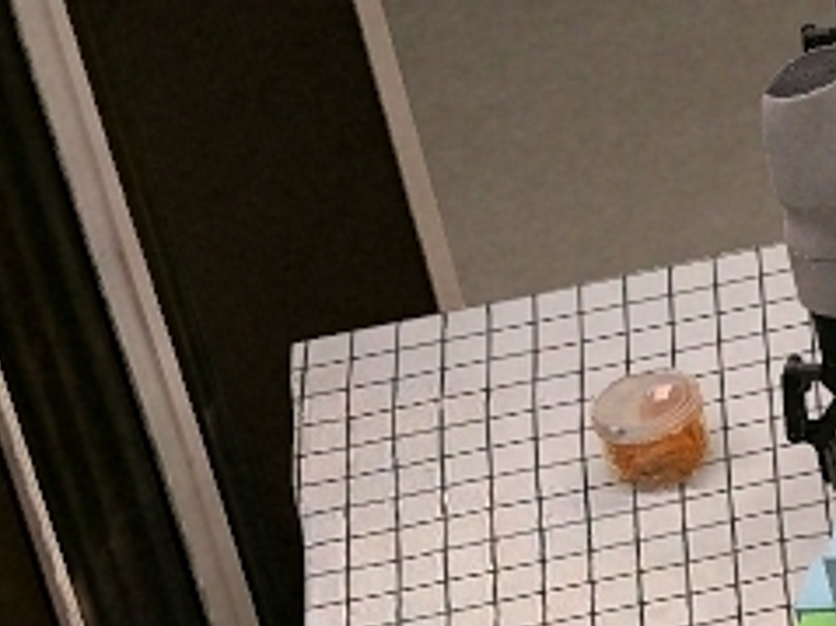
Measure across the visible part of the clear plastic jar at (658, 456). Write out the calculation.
Real size ~ 8.9 cm
Edge pixels: (605, 469), (713, 443)
Size in the image = sqrt((713 - 605)**2 + (469 - 443)**2) = 111 px
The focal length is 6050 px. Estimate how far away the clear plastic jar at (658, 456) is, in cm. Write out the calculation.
Distance from the camera = focal length * real size / size in the image = 6050 * 8.9 / 111 = 485.1 cm
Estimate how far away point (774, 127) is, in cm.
414.1
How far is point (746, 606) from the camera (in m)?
4.631
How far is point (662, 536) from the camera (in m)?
4.747
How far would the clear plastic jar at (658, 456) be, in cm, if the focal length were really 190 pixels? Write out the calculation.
Distance from the camera = focal length * real size / size in the image = 190 * 8.9 / 111 = 15.2 cm
